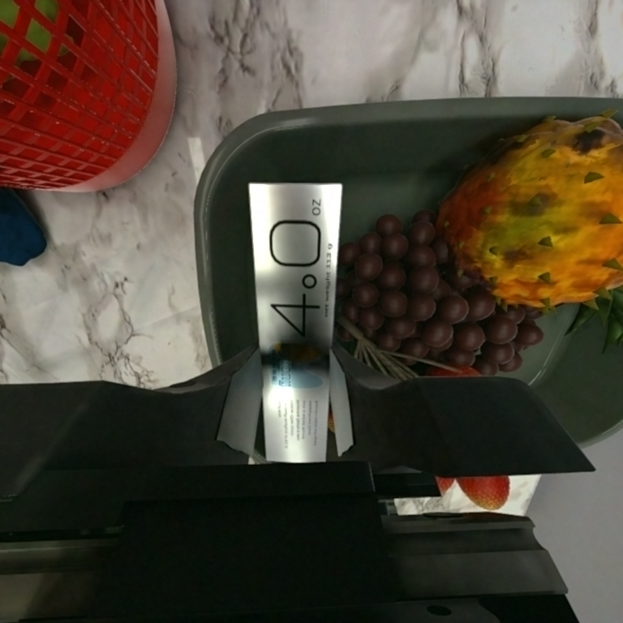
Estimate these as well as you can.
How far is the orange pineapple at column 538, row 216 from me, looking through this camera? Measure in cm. From where the picture was taken, the orange pineapple at column 538, row 216 is about 9.5 centimeters away.
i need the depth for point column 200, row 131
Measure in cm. Point column 200, row 131 is at a depth of 15.0 centimeters.
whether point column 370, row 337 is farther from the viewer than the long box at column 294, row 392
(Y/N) Y
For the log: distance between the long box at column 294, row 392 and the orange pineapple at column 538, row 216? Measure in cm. The segment joining the long box at column 294, row 392 and the orange pineapple at column 538, row 216 has a length of 16.0 centimeters.
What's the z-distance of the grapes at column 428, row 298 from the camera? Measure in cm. Seen from the camera, the grapes at column 428, row 298 lies at a depth of 13.1 centimeters.
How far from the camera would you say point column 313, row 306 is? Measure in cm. Relative to the camera, point column 313, row 306 sits at a depth of 11.6 centimeters.
